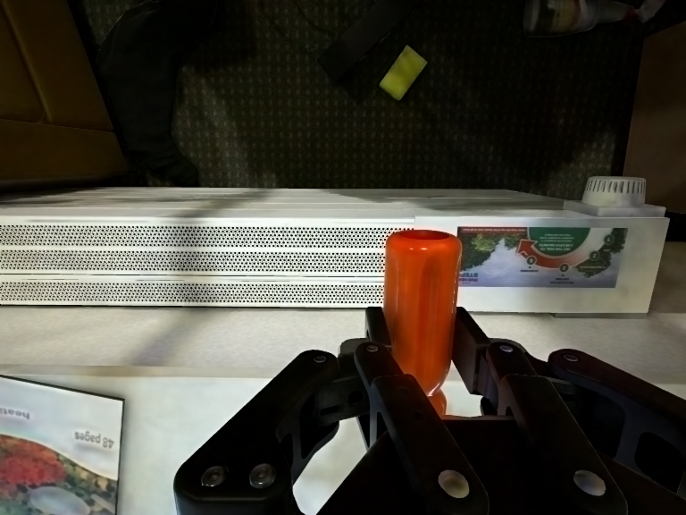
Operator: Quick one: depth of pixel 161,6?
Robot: around 0.824 m
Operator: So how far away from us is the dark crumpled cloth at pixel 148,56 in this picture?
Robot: around 0.880 m
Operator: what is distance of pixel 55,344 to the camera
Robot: around 0.383 m
